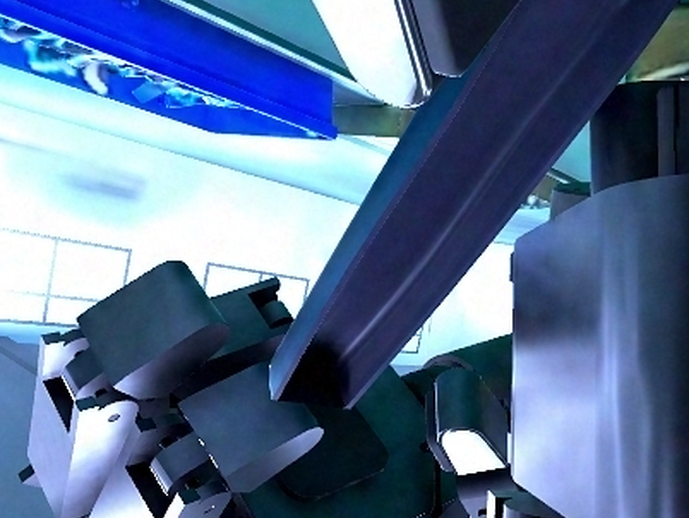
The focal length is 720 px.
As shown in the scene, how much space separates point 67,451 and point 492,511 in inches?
5.12

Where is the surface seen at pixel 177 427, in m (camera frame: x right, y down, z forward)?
(-0.041, 0.042, 0.173)

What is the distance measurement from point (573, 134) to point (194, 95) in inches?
38.62

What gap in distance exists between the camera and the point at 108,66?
1005mm

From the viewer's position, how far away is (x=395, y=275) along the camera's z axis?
136 mm

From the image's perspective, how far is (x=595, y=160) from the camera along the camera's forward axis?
0.111 meters

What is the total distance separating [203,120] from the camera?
1.134 m

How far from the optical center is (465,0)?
0.080 metres

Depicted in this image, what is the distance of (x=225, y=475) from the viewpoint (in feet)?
0.521

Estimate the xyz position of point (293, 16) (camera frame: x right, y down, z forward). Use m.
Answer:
(-0.051, -0.242, 0.758)

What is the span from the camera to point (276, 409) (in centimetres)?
17.2

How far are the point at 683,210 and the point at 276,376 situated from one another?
10.5cm

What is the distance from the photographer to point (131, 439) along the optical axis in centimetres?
16.7

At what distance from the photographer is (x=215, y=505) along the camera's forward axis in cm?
16.4

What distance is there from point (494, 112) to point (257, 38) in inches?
29.87

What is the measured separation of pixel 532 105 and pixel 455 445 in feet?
0.351

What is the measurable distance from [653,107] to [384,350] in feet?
0.210

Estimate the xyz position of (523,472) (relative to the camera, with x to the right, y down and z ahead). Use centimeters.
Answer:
(1.6, 1.9, 6.1)
